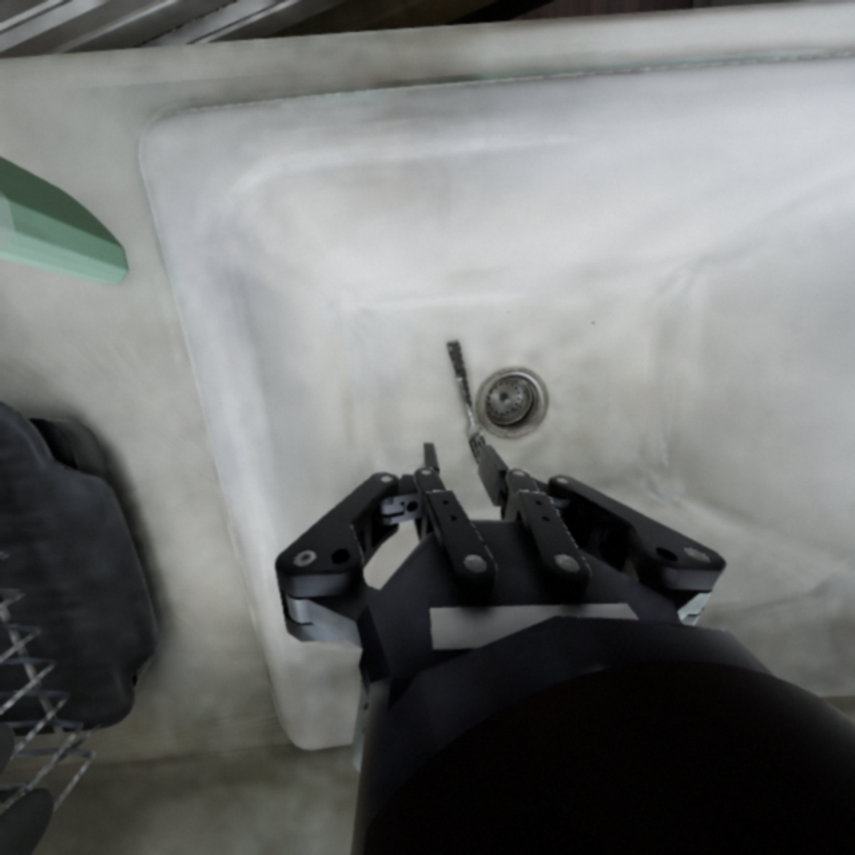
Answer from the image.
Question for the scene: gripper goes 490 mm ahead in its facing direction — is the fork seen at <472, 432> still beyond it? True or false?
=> False
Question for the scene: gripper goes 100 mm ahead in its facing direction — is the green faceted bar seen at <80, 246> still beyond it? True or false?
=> False
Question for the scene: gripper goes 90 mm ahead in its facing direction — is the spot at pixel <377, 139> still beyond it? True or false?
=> False
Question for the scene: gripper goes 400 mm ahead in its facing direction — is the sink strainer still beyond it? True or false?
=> False
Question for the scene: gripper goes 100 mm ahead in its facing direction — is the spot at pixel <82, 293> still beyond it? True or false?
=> False
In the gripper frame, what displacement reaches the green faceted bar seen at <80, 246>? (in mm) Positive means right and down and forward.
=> [-231, -129, +45]
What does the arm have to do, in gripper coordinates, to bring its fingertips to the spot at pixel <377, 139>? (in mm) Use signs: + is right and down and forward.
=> [-47, -193, +59]
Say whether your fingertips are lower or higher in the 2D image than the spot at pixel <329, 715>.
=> Higher
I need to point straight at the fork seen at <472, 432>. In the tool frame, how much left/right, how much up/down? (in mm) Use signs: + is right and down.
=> [+65, +63]
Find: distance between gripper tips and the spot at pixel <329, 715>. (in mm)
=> 310
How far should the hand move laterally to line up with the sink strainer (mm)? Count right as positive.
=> +127
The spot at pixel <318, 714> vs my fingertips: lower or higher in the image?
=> Lower
